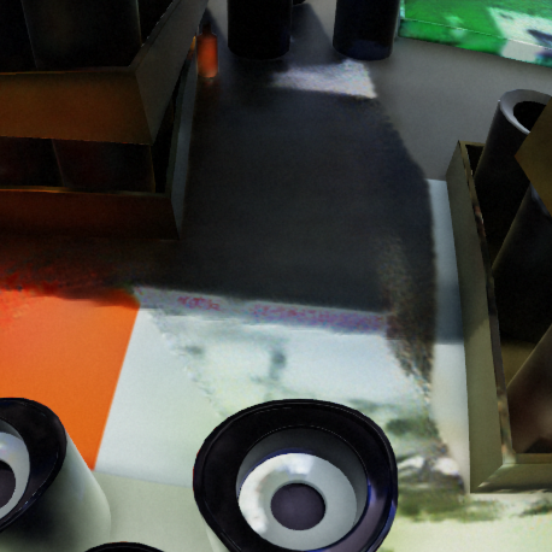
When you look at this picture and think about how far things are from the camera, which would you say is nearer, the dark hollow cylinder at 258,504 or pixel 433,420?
the dark hollow cylinder at 258,504
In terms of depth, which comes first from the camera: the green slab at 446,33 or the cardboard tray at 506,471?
the cardboard tray
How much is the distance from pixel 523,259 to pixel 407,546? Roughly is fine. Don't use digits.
twenty-one centimetres
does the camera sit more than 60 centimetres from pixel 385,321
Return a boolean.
false
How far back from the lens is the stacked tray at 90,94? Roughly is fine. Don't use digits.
thirty-five centimetres
